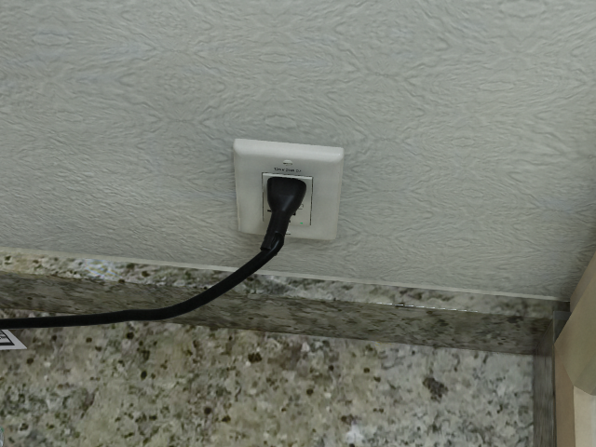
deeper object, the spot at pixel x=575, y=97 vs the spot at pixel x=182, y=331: the spot at pixel x=182, y=331
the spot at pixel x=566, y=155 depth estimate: 0.668 m
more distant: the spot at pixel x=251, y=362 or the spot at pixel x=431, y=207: the spot at pixel x=251, y=362
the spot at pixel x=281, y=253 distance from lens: 0.821 m
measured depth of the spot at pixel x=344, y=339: 0.903 m
